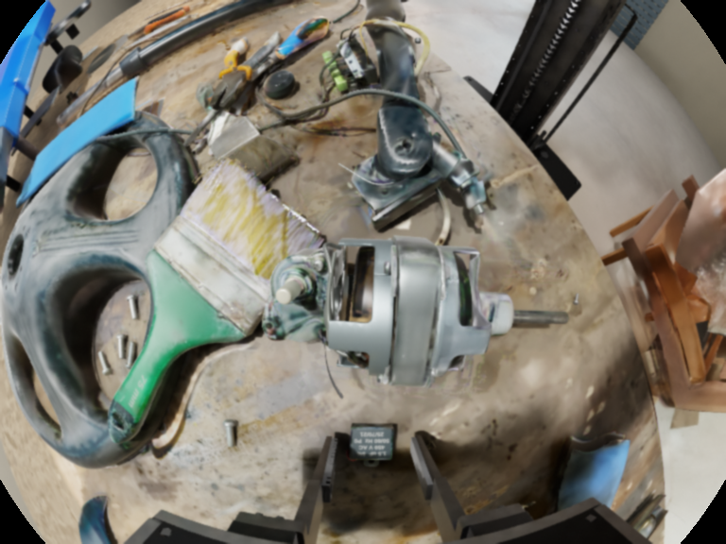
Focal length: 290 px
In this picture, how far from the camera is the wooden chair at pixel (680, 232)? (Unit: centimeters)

About 48.2 centimeters

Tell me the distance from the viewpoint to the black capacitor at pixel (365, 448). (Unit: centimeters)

About 16.6 centimeters

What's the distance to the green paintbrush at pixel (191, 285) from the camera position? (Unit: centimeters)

About 17.1 centimeters

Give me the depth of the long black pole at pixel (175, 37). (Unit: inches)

About 10.7 inches

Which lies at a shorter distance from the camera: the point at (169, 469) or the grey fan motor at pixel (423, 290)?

The grey fan motor at pixel (423, 290)

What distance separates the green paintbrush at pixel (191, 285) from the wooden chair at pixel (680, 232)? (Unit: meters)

About 1.128 meters

